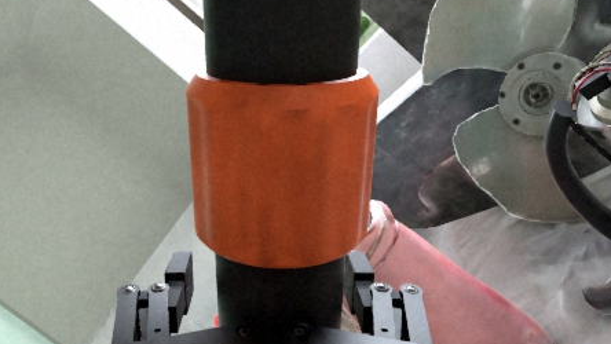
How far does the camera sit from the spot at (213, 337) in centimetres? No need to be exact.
12
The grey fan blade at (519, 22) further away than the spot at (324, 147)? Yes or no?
yes
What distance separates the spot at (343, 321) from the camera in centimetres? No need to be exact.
48
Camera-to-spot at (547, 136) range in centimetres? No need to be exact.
47
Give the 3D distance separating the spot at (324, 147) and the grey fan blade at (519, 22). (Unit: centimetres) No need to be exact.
60
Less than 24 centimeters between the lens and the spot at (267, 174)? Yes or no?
yes
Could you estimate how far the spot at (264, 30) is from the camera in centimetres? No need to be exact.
11
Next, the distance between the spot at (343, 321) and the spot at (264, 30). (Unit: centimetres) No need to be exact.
42
